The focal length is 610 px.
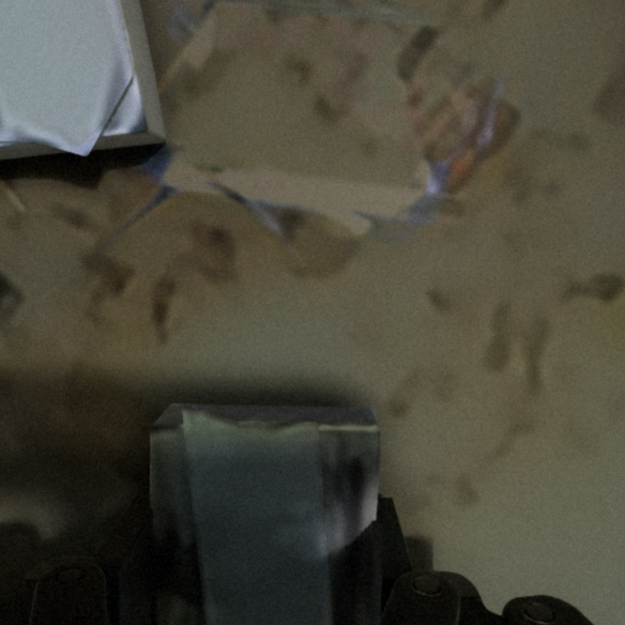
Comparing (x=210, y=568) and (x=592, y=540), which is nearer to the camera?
(x=210, y=568)

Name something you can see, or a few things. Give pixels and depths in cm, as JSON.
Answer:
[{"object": "white block", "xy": [142, 127], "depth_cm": 12.9}]

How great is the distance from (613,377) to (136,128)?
130 mm

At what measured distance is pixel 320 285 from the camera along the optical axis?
0.500ft

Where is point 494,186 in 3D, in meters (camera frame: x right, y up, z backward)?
(0.045, 0.031, -0.148)

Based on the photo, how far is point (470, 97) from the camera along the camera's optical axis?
0.145 meters

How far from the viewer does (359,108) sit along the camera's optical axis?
0.146 metres

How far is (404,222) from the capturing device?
0.492 feet

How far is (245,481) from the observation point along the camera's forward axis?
0.452ft

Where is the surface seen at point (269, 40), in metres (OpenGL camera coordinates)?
(-0.010, 0.065, -0.144)

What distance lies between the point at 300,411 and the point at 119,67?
0.288 feet

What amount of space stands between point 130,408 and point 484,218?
10.2 cm

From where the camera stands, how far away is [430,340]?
0.506 feet

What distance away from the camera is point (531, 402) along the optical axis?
0.156 m

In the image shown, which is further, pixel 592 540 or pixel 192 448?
pixel 592 540

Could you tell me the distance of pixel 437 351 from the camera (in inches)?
6.09

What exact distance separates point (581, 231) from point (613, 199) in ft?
0.035
